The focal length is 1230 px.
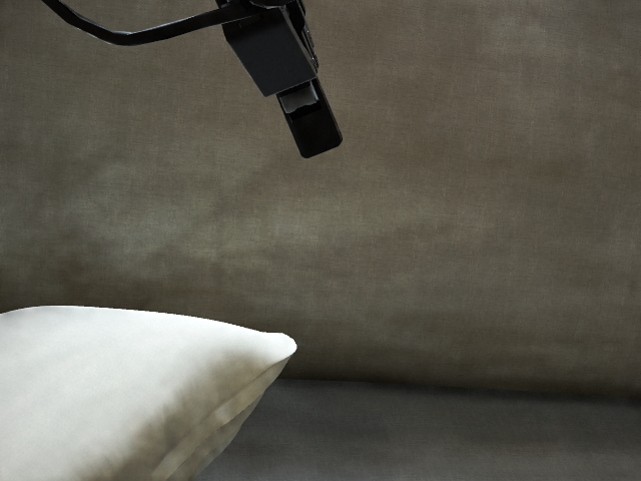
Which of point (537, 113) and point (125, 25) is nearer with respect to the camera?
point (125, 25)

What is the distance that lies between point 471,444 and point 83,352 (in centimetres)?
34.8

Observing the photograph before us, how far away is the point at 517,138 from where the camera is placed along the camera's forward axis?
0.990 m

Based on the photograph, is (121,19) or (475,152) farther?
(475,152)

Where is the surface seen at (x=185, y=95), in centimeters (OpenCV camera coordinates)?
(-10.3, -11.1, 94.2)

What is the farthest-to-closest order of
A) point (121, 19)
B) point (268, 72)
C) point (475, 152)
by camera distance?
point (475, 152), point (121, 19), point (268, 72)

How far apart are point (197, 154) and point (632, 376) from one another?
424mm

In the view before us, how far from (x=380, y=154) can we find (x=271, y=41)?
44.3 cm

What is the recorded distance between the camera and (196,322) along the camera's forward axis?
82.7 cm

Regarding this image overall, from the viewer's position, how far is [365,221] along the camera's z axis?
988 millimetres

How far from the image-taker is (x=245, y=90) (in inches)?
37.36

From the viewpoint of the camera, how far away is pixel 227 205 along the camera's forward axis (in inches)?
38.05

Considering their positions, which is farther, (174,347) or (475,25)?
(475,25)

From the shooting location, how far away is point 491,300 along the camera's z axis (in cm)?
102.0

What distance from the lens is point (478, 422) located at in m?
1.012

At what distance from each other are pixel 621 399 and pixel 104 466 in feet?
1.727

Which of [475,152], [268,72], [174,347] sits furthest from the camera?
[475,152]

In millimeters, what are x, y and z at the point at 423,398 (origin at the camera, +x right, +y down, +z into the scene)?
(86, 133, 1033)

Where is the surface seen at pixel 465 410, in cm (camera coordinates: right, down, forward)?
(12.1, 14.2, 102.5)

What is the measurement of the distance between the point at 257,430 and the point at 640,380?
34.3cm

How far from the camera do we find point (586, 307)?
1032mm

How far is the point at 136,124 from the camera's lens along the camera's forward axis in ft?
3.084

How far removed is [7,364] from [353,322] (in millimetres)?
319
